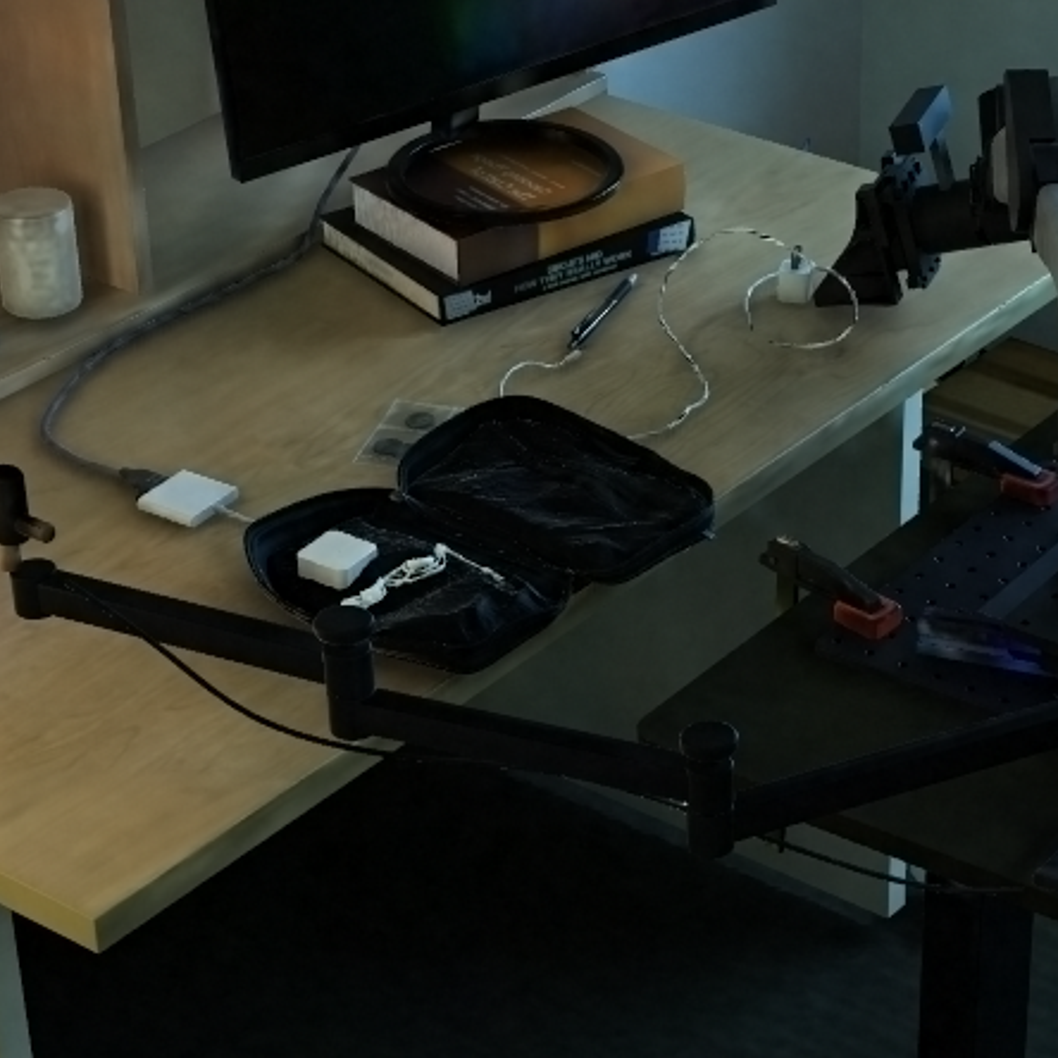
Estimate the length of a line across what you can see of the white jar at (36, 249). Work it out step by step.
Actual size: about 10.6 cm
Edge pixels: (27, 188), (46, 316)
Apparent size = sqrt((46 - 27)^2 + (316 - 188)^2) = 129 px
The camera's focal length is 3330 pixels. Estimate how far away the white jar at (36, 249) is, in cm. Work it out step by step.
Distance from the camera = focal length * actual size / apparent size = 3330 * 10.6 / 129 = 273.6 cm
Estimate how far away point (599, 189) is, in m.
2.776
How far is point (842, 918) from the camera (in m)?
3.337
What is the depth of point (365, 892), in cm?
338.4
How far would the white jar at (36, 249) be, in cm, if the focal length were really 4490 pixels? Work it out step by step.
Distance from the camera = focal length * actual size / apparent size = 4490 * 10.6 / 129 = 368.9 cm
